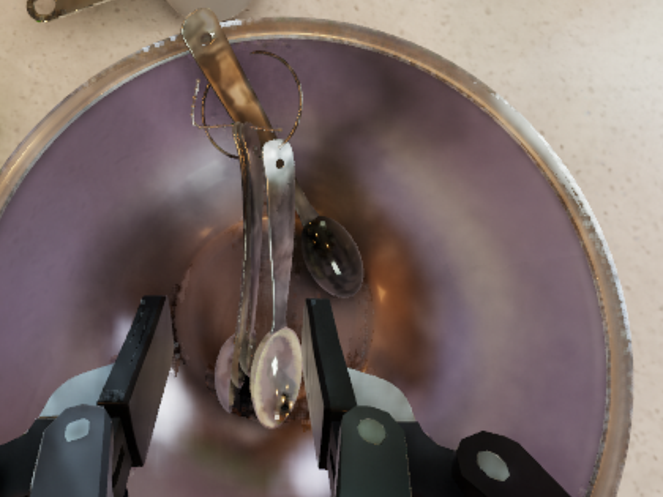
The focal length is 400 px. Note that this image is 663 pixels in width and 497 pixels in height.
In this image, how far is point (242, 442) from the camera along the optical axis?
0.571 ft

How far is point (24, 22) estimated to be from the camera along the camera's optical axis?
175mm

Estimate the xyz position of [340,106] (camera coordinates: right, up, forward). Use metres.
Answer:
(0.000, 0.056, 0.158)

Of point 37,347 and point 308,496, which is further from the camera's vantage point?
point 308,496

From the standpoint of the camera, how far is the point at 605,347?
13.7 centimetres

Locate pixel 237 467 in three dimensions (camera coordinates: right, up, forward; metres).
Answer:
(-0.043, -0.091, 0.167)

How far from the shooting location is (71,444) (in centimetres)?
6.3

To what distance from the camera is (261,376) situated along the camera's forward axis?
17.6cm

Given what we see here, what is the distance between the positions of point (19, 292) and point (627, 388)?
0.609 ft

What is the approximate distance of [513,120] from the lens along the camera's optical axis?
0.137 metres

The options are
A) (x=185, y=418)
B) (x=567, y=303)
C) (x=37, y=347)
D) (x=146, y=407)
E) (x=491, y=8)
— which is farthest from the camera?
(x=491, y=8)

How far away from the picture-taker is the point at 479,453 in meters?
0.077

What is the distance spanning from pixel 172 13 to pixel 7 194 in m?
0.145

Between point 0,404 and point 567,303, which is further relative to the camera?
point 567,303

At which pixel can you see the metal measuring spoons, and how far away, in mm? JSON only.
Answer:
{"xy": [228, 78], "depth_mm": 125}

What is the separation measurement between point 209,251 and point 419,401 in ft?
0.369

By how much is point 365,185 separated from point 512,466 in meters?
0.128

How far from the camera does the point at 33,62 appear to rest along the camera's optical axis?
0.174 meters
